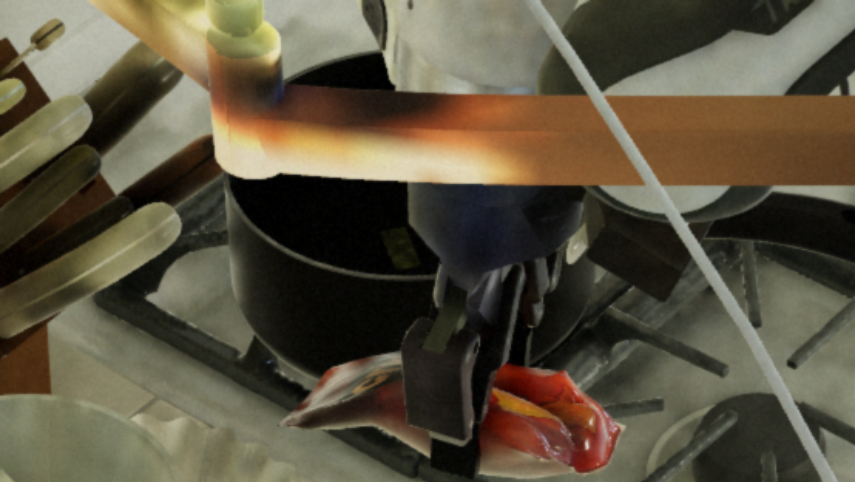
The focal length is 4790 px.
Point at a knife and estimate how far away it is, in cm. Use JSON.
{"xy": [73, 124], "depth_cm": 209.0}
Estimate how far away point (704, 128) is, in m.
1.593
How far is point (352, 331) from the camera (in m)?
2.342
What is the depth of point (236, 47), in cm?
161.3
